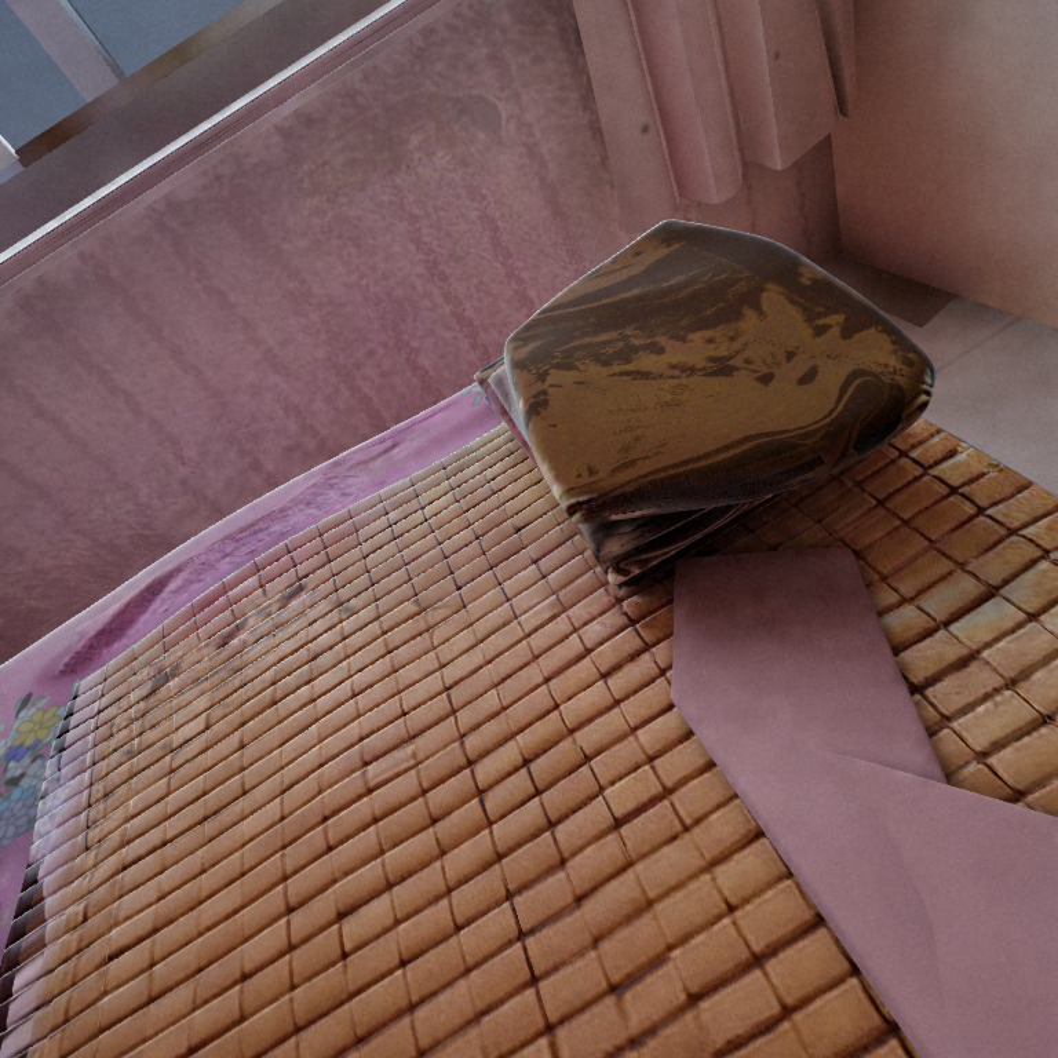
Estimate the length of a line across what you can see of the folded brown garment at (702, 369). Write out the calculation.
Real size ≈ 23.2 cm
Edges: (533, 454), (857, 292)
Size in the image = √((857 - 533)² + (454 - 292)²) = 362 px
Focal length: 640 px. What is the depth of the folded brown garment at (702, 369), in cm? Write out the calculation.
Distance = focal length · real size / size in the image = 640 · 23.2 / 362 = 41.0 cm
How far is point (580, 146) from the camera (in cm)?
118.9
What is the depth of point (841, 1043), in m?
0.27
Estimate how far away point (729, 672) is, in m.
0.39
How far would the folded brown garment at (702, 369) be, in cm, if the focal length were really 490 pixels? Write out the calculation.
Distance = focal length · real size / size in the image = 490 · 23.2 / 362 = 31.4 cm
